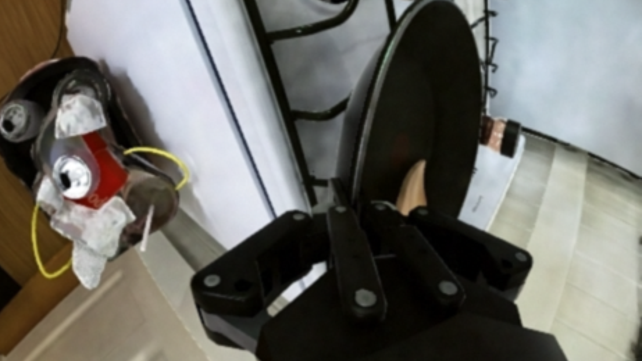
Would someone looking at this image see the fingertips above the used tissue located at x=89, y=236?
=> Yes
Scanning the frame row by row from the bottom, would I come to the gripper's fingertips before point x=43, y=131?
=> Yes
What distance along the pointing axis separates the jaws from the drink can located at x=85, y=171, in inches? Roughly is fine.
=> Roughly 5 in
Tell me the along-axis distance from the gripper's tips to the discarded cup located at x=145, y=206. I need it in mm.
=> Roughly 203 mm
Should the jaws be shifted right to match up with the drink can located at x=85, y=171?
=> No
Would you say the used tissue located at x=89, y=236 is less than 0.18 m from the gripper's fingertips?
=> No
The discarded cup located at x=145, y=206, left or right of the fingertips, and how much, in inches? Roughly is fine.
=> 9 in left
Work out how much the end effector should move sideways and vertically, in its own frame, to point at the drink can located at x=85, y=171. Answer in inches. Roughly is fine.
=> 10 in left; 1 in down
